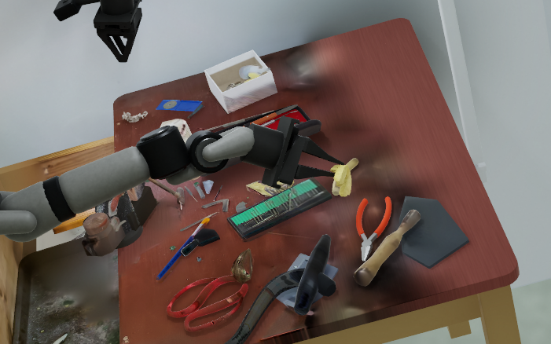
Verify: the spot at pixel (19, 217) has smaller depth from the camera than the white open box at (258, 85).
yes
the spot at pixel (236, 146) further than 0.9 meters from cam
yes
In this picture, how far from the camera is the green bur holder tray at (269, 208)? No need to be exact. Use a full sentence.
From where the picture was taken, the green bur holder tray at (269, 208) is about 2.0 meters away.
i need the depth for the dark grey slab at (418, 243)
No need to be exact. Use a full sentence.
The depth at the dark grey slab at (418, 243) is 1.8 meters.
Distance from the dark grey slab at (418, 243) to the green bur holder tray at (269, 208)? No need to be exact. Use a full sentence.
The distance separating the green bur holder tray at (269, 208) and the dark grey slab at (418, 243) is roughly 0.3 meters.
